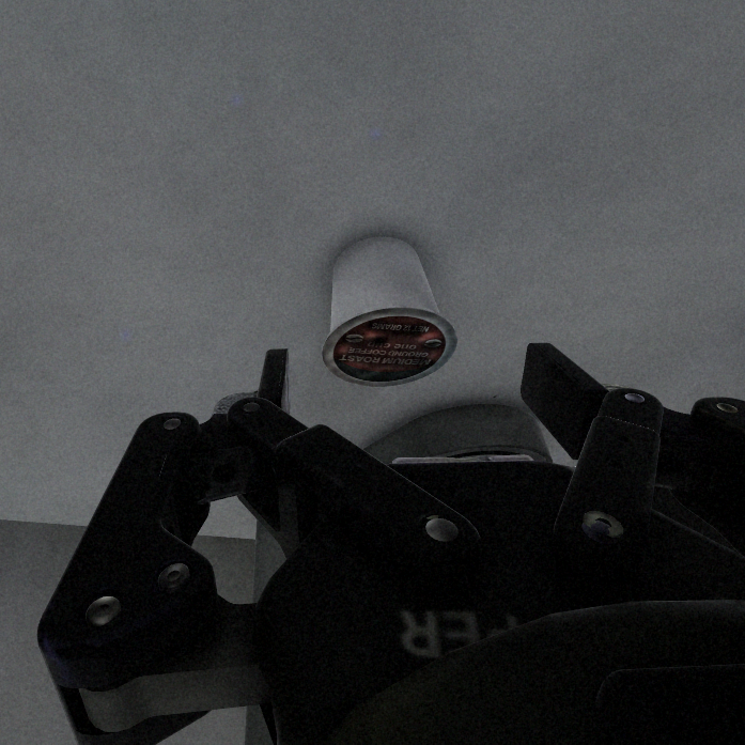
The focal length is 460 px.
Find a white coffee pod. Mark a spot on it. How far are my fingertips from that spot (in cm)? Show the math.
Where the fingertips would meet: pixel (401, 355), depth ≈ 17.1 cm
White coffee pod: pixel (382, 296), depth ≈ 16.1 cm
Ahead = object depth − fingertip depth = 16.1 − 17.1 = -1.0 cm
Right of the fingertips ≈ -0.8 cm
Down from the fingertips ≈ -2.1 cm
Total distance = √(ahead² + right² + down²) = √((-1.0)² + (-0.8)² + (-2.1)²) = 2.5 cm
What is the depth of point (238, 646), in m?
0.068
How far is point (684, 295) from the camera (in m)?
0.221
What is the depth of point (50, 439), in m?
0.320
